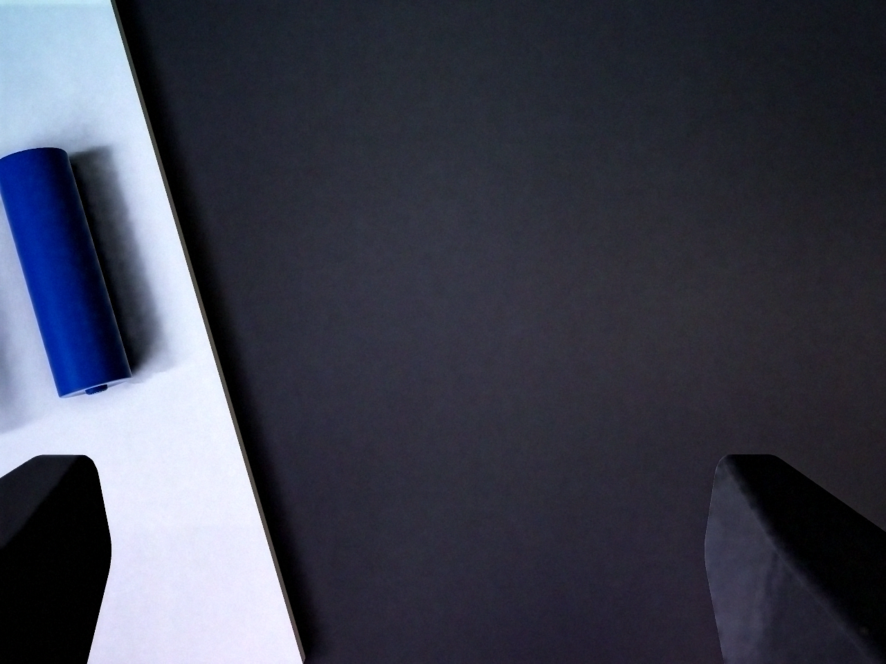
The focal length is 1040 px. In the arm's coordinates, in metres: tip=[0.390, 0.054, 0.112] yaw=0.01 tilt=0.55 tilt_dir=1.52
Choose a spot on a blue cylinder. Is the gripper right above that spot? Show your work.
Blue cylinder: pixel (44, 173)
Where the gripper would land: (405, 432)
Gap right in the image ≈ -0.072 m
Gap up in the image ≈ 0.052 m
Image right, in the arm's axes = (cos(yaw), sin(yaw)) = (cos(0.01), sin(0.01)) = (1.000, 0.010)
Image up, in the arm's axes = (-sin(yaw), cos(yaw)) = (-0.010, 1.000)
Move = gap right × image right + gap up × image up = -0.072 × (1.000, 0.010) + 0.052 × (-0.010, 1.000) = (-0.073, 0.051) m
Goal = tip + move = (0.390, 0.054) + (-0.073, 0.051) = (0.317, 0.105) m
Length of the move = √((-0.073)² + 0.051²) = 0.089 m
Lined up (within 0.02 m)? 0.089 ≥ 0.02, so no
